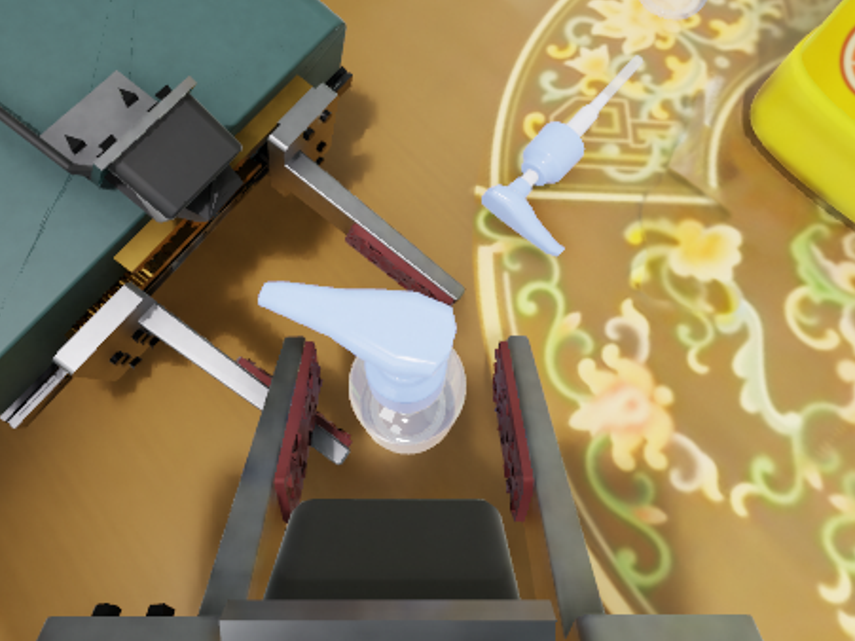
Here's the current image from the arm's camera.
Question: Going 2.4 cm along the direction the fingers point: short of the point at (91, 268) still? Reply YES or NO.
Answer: NO.

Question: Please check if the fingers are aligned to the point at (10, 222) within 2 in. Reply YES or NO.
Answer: NO.

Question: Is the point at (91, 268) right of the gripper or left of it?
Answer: Pretty sure it's left.

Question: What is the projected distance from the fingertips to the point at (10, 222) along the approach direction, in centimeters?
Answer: 1.4 cm in the pointing direction.

